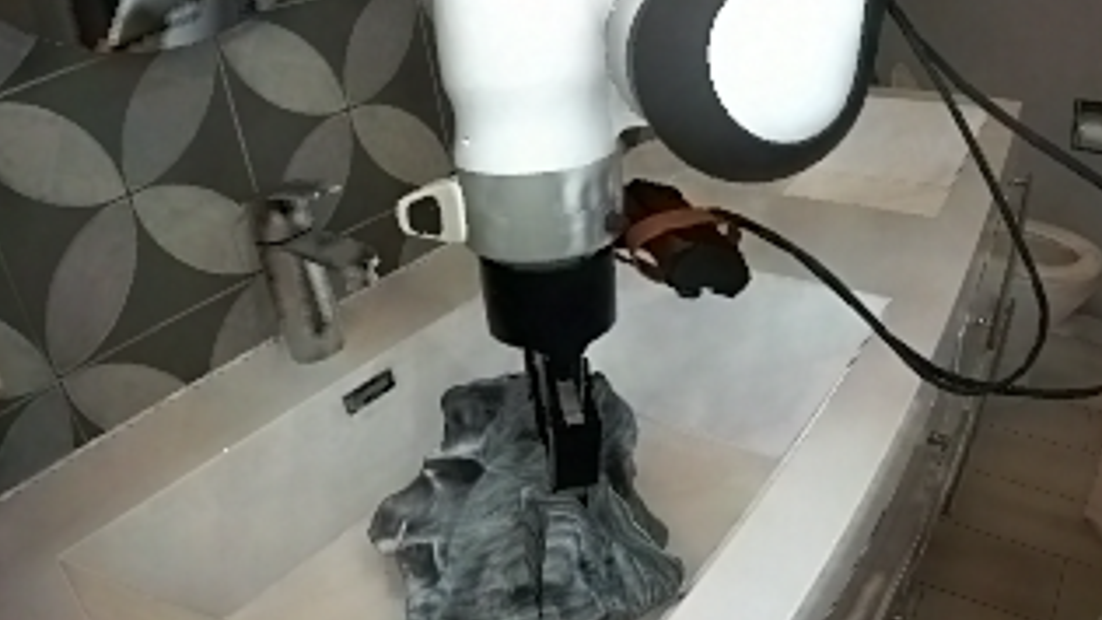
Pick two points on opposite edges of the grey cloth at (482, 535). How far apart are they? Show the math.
Physical span: about 17.1 cm
Opposite edges: (399, 567), (632, 479)
Span in the image = sqrt((632 - 399)^2 + (567 - 479)^2) = 249 px
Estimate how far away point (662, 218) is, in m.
0.36
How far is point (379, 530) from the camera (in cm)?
48.5
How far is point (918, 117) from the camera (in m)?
1.02
